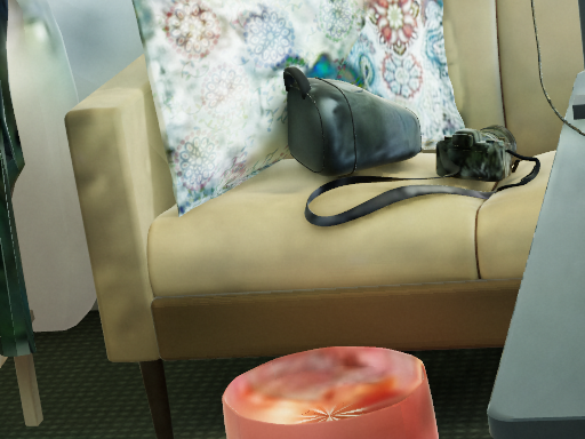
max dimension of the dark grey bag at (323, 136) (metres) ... 0.25
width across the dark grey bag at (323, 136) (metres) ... 0.17
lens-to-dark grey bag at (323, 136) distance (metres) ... 2.86
